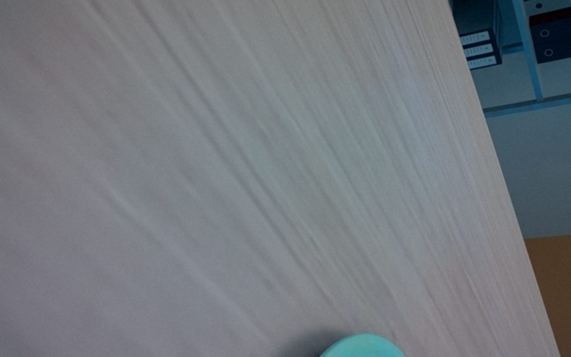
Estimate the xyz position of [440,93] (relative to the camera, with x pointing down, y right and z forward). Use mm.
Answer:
(-65, 118, 506)

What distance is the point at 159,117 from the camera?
190mm

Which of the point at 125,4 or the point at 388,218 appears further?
the point at 388,218

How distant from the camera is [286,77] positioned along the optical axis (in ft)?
0.88

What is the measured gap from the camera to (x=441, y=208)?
1.516ft

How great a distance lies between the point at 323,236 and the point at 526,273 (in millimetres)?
569

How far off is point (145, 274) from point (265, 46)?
0.11 meters

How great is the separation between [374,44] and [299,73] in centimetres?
11.2

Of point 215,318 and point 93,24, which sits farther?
point 215,318

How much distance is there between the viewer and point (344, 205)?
12.02 inches

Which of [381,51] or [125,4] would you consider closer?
[125,4]

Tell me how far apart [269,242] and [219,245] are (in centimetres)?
3.2

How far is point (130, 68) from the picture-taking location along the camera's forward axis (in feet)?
0.59

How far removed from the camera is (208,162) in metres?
0.21

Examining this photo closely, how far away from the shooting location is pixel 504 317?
618 mm

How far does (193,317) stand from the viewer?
192mm

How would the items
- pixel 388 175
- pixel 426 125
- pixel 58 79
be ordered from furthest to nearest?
pixel 426 125 → pixel 388 175 → pixel 58 79

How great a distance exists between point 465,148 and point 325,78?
0.952 ft

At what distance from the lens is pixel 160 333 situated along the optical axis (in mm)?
178

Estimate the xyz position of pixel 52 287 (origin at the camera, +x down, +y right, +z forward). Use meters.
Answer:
(0.024, -0.052, 0.147)

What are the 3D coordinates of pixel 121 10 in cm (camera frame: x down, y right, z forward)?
(-4.6, -4.5, 18.1)

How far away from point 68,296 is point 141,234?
3.0 cm

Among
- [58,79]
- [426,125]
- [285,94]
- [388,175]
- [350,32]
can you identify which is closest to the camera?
[58,79]
